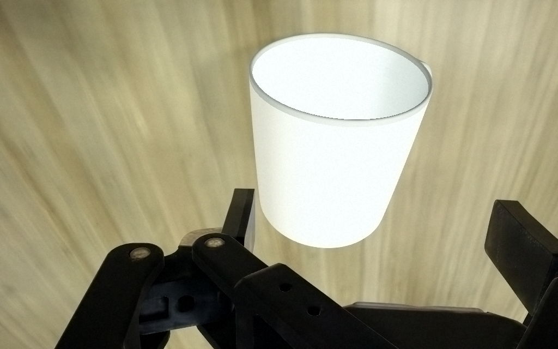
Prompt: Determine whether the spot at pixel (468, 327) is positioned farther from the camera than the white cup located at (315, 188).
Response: no

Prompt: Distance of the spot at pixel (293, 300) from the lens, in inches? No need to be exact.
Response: 3 inches

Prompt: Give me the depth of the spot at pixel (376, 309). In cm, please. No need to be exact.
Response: 9 centimetres

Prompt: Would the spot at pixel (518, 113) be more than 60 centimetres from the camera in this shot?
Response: no

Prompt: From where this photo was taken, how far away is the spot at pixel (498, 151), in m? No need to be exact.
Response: 0.27 metres

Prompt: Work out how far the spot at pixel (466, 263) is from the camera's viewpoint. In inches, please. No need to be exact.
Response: 14 inches

